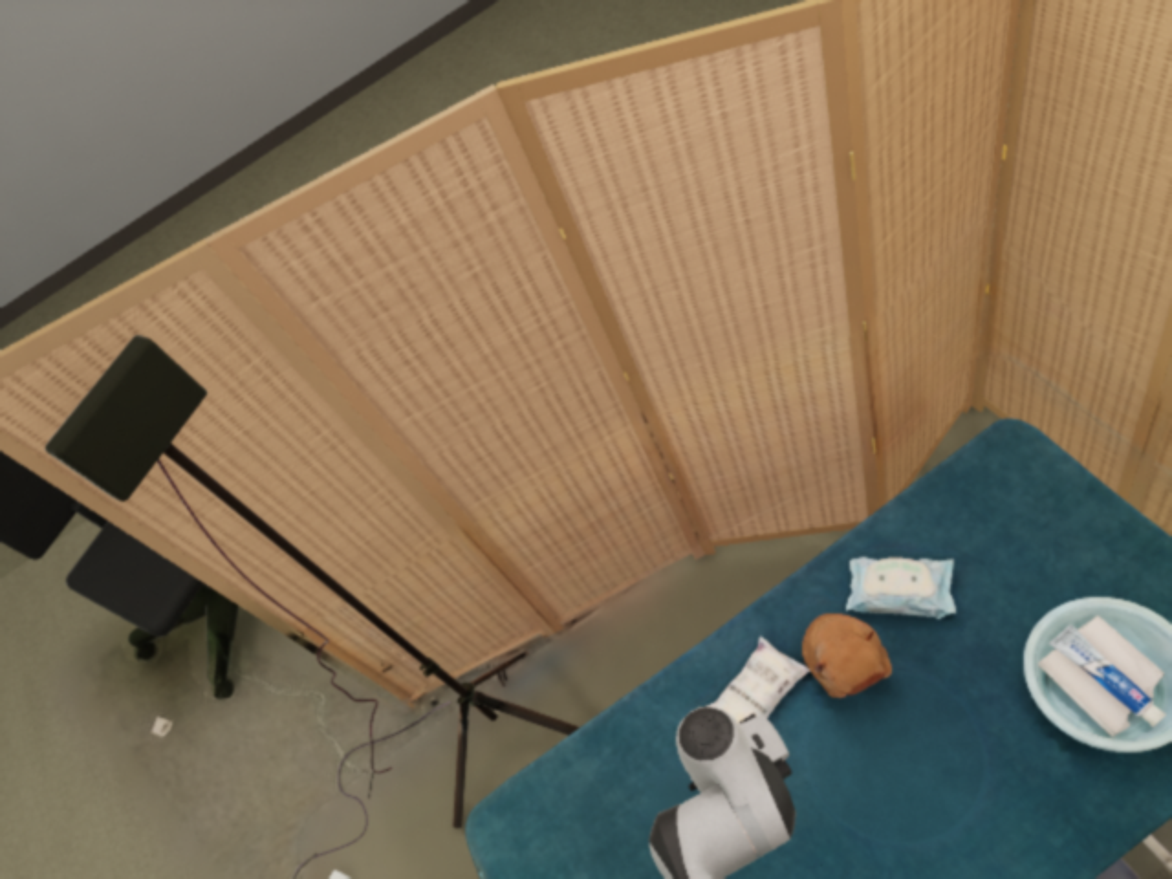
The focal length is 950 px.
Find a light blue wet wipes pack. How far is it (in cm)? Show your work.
Pixel: (916, 596)
Edges: (851, 586), (950, 588)
Apparent size = sqrt((950 - 851)^2 + (588 - 586)^2) = 99 px
True size: about 17.9 cm
Distance = focal length * true size / apparent size = 950 * 17.9 / 99 = 171.8 cm
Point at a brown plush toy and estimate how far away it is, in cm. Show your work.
Pixel: (832, 636)
Edges: (823, 615), (864, 689)
Apparent size = sqrt((864 - 823)^2 + (689 - 615)^2) = 85 px
True size: about 15.8 cm
Distance = focal length * true size / apparent size = 950 * 15.8 / 85 = 176.6 cm
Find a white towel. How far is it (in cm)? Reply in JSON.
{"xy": [1114, 709], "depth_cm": 158.2}
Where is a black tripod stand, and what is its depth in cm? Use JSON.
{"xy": [147, 412], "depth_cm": 147.0}
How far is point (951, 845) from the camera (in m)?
1.590
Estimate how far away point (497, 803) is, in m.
1.857
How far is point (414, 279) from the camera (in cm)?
169.3
